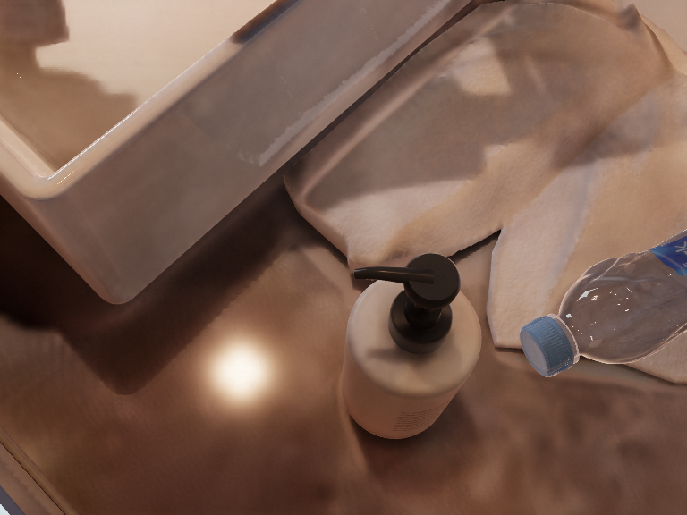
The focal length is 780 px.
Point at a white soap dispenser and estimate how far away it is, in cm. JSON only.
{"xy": [403, 398], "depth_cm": 35.7}
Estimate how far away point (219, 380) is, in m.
0.46
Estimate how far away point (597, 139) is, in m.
0.53
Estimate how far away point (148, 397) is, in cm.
45.8
